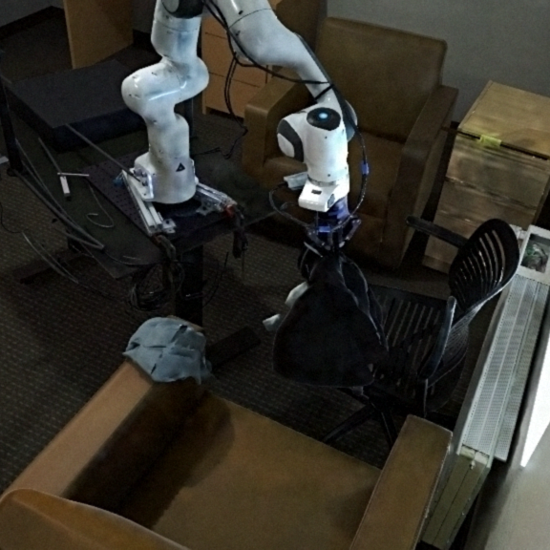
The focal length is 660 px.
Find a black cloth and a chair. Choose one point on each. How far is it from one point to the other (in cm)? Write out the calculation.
Black cloth: at (348, 320), depth ≈ 155.6 cm
Chair: at (437, 369), depth ≈ 167.7 cm
Offset across the image ≈ 26.9 cm
Depth offset = 167.7 - 155.6 = 12.1 cm
Straight-line distance = √(offset across the image² + depth offset²) = √(26.9² + 12.1²) = 29.5 cm
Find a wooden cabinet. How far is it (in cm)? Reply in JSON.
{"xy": [538, 139], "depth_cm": 259.3}
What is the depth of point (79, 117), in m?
2.164
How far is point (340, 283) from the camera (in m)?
1.492
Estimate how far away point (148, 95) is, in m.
1.640
